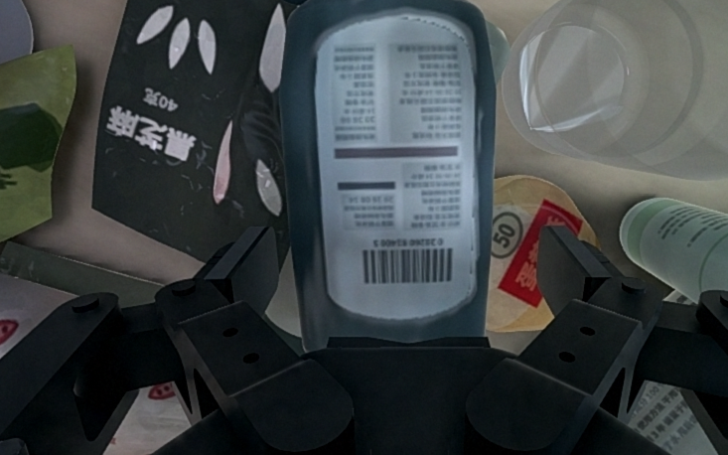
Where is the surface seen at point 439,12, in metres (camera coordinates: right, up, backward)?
(0.020, 0.057, -0.115)

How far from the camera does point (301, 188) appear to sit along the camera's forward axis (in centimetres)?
13.1

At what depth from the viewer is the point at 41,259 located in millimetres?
216

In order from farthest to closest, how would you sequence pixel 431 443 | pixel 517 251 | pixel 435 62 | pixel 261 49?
pixel 517 251
pixel 261 49
pixel 435 62
pixel 431 443

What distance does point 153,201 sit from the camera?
0.596ft

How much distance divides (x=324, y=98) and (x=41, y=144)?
143 mm

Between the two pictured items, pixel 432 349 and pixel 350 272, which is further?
pixel 350 272

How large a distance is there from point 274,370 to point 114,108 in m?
0.146

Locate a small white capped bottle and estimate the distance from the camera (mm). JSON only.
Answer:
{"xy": [712, 261], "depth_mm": 135}

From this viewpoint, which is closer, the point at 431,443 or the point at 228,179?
the point at 431,443

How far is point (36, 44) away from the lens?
20.5 cm

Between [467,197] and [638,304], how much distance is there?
0.167 feet

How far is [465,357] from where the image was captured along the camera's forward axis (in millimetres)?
81

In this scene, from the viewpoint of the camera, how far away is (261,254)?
136 mm

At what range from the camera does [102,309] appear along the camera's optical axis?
10.1cm

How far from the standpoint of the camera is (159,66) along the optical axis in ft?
0.555

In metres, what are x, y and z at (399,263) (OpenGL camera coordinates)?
(0.011, -0.010, -0.130)
